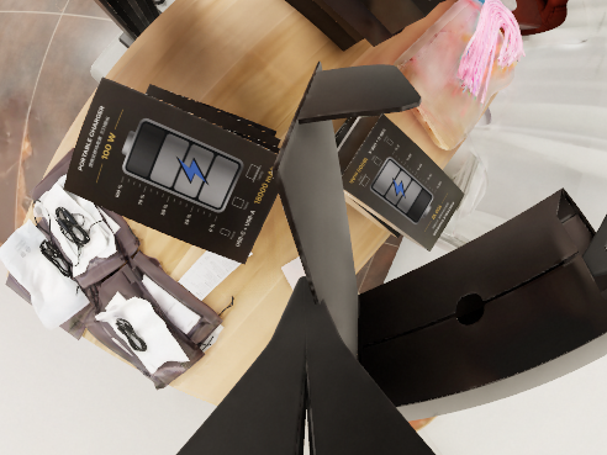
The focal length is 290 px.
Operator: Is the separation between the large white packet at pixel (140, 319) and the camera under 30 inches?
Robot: yes
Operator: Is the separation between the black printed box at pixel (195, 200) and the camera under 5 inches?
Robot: no
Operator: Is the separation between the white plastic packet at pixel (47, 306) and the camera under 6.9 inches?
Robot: no
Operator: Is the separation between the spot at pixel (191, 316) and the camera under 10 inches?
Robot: no
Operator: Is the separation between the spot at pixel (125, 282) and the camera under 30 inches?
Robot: yes
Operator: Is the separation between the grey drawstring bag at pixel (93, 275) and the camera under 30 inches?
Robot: yes
